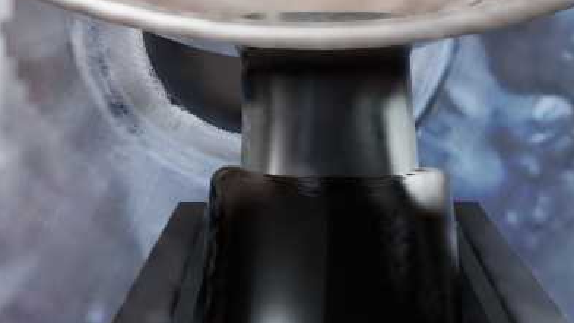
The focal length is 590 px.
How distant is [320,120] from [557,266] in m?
0.11

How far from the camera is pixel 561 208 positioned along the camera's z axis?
0.15 metres

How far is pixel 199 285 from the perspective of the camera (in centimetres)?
6.4

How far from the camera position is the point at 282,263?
6.2 cm

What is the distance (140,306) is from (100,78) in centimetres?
11.2

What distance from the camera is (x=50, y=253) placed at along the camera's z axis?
0.497 ft

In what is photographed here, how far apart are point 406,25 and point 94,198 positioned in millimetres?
110

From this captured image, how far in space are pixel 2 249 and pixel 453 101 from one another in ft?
0.40

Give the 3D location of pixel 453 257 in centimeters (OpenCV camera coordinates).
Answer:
(1.8, 1.1, 6.6)

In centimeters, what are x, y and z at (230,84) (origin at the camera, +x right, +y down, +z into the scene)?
(-1.8, -2.5, 19.0)

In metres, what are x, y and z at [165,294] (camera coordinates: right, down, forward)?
(-0.012, 0.014, 0.061)

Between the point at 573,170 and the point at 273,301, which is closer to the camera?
the point at 273,301

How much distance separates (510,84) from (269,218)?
111mm

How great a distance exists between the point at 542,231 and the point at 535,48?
0.05 m

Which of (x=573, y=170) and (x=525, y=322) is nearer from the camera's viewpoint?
(x=525, y=322)

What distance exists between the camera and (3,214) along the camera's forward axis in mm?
152

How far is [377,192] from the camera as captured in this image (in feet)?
0.21

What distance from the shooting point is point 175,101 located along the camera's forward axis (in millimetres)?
164

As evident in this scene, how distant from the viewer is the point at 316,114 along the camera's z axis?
7.0 cm

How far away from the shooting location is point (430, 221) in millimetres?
65
